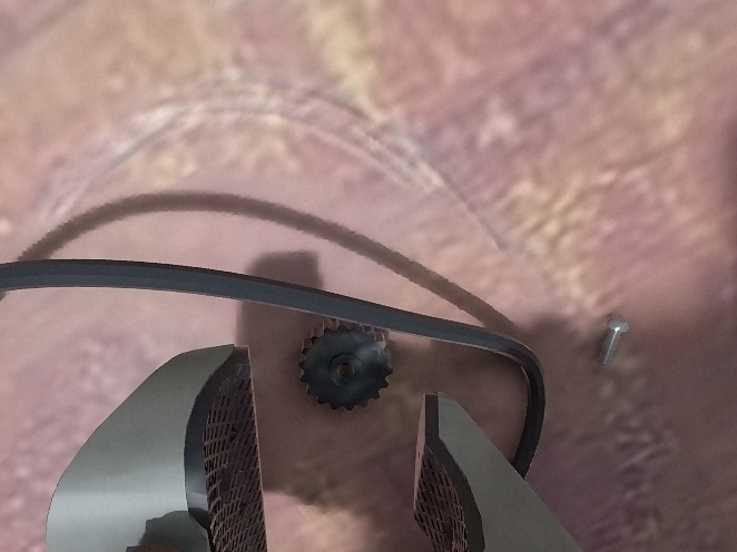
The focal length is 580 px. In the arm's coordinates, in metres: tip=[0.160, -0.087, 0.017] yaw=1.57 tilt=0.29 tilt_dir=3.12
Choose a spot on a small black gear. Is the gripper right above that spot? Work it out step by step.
Small black gear: at (355, 338)
Spot straight below the gripper: (337, 383)
Offset right in the picture ≈ 0.004 m
Offset up in the picture ≈ 0.011 m
Picture right, in the arm's axes = (cos(yaw), sin(yaw)) = (cos(1.57), sin(1.57)) = (0.001, 1.000)
Picture up, in the arm's axes = (-sin(yaw), cos(yaw)) = (-1.000, 0.001)
Move = offset right * picture right + offset up * picture up = 0.004 * (0.001, 1.000) + 0.011 * (-1.000, 0.001) = (-0.011, 0.004) m
Goal = tip + move = (0.160, -0.087) + (-0.011, 0.004) = (0.149, -0.083) m
Length of the move = sqrt((-0.011)^2 + 0.004^2) = 0.012 m
Lined up (within 0.02 m)? 0.012 < 0.02, so yes
